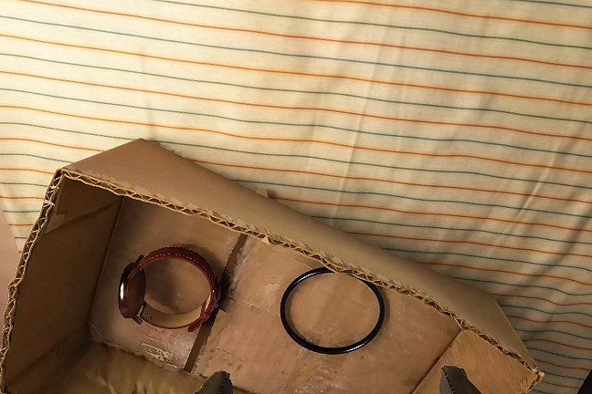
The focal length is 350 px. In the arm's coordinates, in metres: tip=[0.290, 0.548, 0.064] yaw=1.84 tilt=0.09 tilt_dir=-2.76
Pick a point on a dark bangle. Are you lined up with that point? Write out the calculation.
Dark bangle: at (324, 271)
Spot straight below the gripper: (336, 200)
Offset right in the picture ≈ -0.008 m
Offset up in the picture ≈ -0.043 m
Picture right, in the arm's axes = (cos(yaw), sin(yaw)) = (cos(1.84), sin(1.84)) = (-0.266, 0.964)
Picture up, in the arm's axes = (-sin(yaw), cos(yaw)) = (-0.964, -0.266)
Move = offset right * picture right + offset up * picture up = -0.008 * (-0.266, 0.964) + (-0.043) * (-0.964, -0.266) = (0.044, 0.004) m
Target = tip + move = (0.290, 0.548) + (0.044, 0.004) = (0.334, 0.552) m
Distance to move = sqrt(0.044^2 + 0.004^2) = 0.044 m
Lined up (within 0.02 m)? 0.044 >= 0.02, so no
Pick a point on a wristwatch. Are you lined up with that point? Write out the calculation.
Wristwatch: at (136, 279)
Spot straight below the gripper: (336, 200)
Offset right in the picture ≈ -0.119 m
Offset up in the picture ≈ -0.039 m
Picture right, in the arm's axes = (cos(yaw), sin(yaw)) = (cos(1.84), sin(1.84)) = (-0.266, 0.964)
Picture up, in the arm's axes = (-sin(yaw), cos(yaw)) = (-0.964, -0.266)
Move = offset right * picture right + offset up * picture up = -0.119 * (-0.266, 0.964) + (-0.039) * (-0.964, -0.266) = (0.069, -0.104) m
Target = tip + move = (0.290, 0.548) + (0.069, -0.104) = (0.359, 0.444) m
Distance to move = sqrt(0.069^2 + (-0.104)^2) = 0.125 m
Lined up (within 0.02 m)? 0.125 >= 0.02, so no
